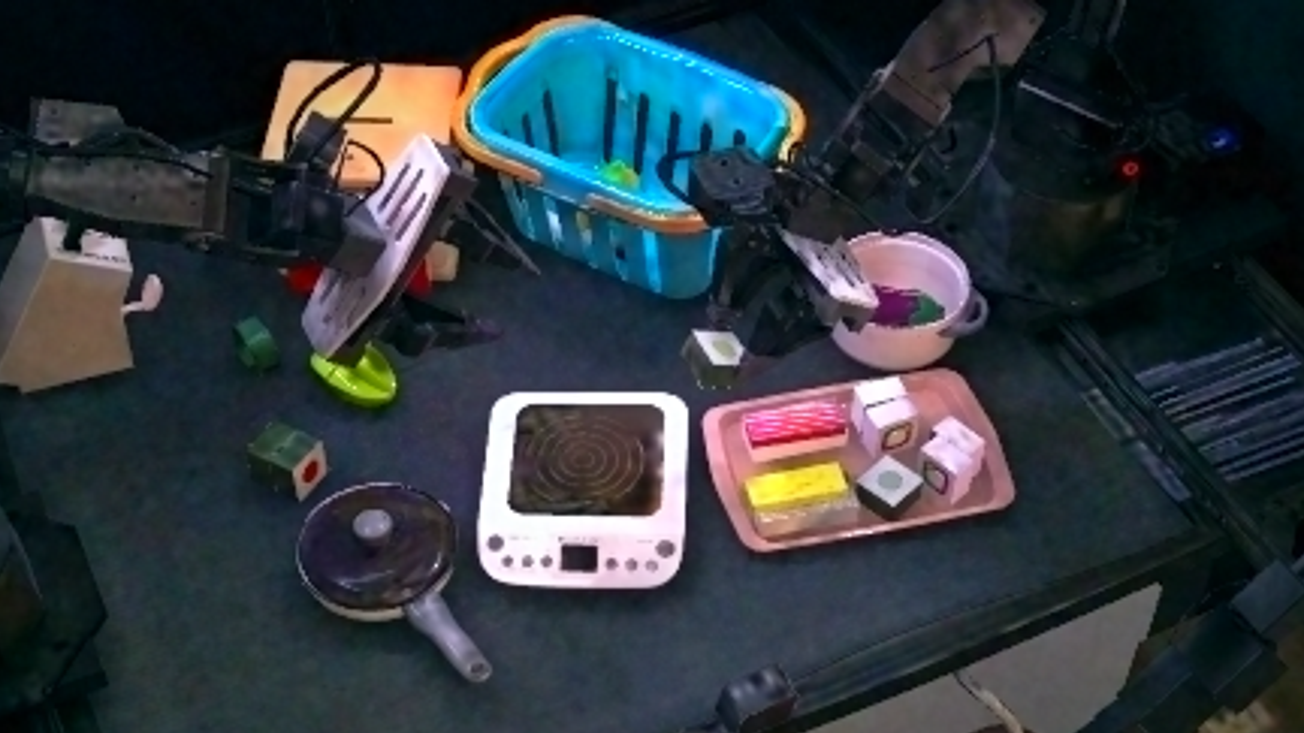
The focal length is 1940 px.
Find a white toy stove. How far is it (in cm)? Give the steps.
Position in the image: (599, 478)
Edges: (483, 491), (684, 491)
Span in the image = 684 − 483 = 201 px
Actual span ≈ 15.1 cm
Depth = focal length × actual span / span in the image = 1940 × 15.1 / 201 = 145.7 cm
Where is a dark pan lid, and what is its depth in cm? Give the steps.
Position in the image: (384, 547)
Edges: (296, 548), (458, 548)
Span in the image = 458 − 296 = 162 px
Actual span ≈ 11.8 cm
Depth = focal length × actual span / span in the image = 1940 × 11.8 / 162 = 141.3 cm
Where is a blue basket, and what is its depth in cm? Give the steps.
Position in the image: (728, 98)
Edges: (570, 257), (662, 42)
Span in the image = √((662 − 570)² + (257 − 42)²) = 234 px
Actual span ≈ 19.7 cm
Depth = focal length × actual span / span in the image = 1940 × 19.7 / 234 = 163.3 cm
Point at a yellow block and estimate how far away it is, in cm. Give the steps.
Position in the image: (780, 499)
Edges: (746, 497), (844, 478)
Span in the image = √((844 − 746)² + (497 − 478)²) = 100 px
Actual span ≈ 7.7 cm
Depth = focal length × actual span / span in the image = 1940 × 7.7 / 100 = 149.4 cm
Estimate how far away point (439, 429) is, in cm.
153.9
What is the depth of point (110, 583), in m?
1.439
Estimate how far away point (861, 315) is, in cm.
130.1
